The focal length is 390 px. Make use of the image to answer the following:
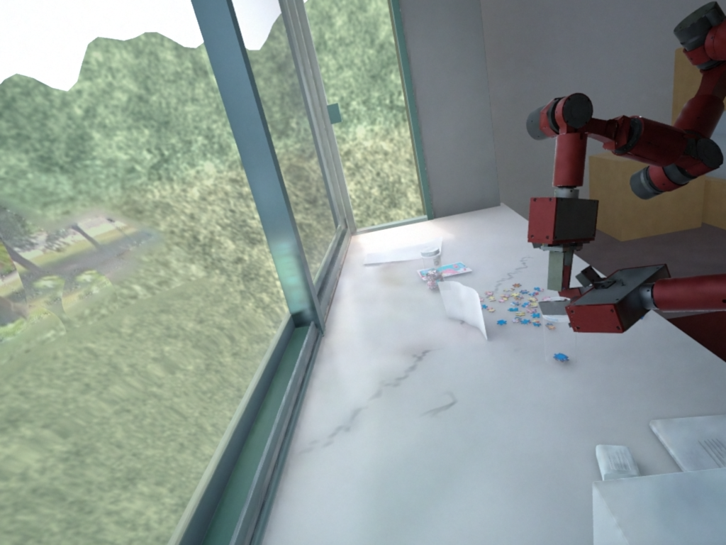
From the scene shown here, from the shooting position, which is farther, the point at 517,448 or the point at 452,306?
the point at 452,306

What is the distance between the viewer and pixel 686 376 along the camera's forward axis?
639mm

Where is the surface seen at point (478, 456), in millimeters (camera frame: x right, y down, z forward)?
(171, 274, 584)

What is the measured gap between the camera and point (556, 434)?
0.590 m

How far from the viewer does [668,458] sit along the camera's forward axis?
0.517 meters

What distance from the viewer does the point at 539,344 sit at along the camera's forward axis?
80.3 cm

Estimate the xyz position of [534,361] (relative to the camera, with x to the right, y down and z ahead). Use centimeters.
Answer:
(33.0, 17.1, 75.7)

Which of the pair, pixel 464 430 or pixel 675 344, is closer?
pixel 464 430

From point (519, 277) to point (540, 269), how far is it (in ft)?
0.249

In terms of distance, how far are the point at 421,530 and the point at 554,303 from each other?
407 millimetres

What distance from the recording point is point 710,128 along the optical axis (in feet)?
2.661

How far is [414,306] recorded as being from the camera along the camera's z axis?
42.69 inches

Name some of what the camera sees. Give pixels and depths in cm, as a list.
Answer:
- white paper sheet (409, 250): 152.4 cm
- clear jar (432, 267): 110.9 cm
- curled picture sheet (463, 306): 93.5 cm

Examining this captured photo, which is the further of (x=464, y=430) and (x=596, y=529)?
(x=464, y=430)

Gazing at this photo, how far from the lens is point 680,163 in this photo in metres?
0.741

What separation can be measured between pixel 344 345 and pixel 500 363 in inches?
14.63

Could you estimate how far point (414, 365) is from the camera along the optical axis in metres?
0.831

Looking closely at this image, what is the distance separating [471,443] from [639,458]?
219mm
